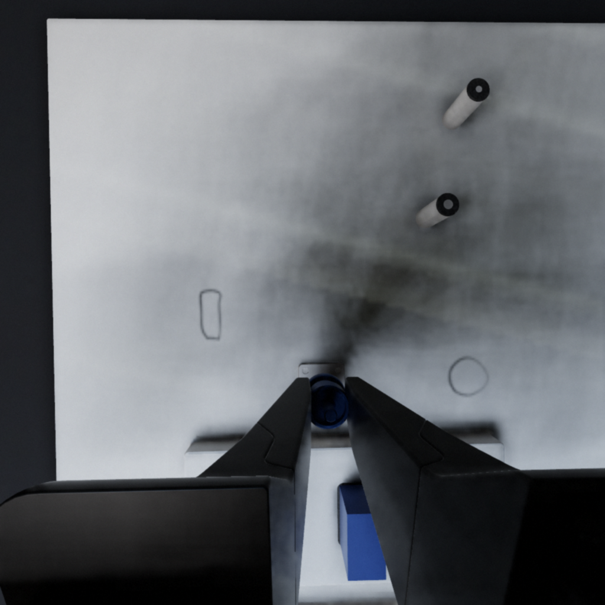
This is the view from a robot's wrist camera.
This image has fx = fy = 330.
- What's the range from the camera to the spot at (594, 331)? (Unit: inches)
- 5.1 in
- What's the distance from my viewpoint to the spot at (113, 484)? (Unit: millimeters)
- 33 mm
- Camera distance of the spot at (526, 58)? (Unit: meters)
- 0.128 m
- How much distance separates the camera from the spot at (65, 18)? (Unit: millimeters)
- 129 mm
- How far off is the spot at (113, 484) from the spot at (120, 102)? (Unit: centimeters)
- 14.0 cm
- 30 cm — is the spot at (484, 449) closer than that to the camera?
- Yes
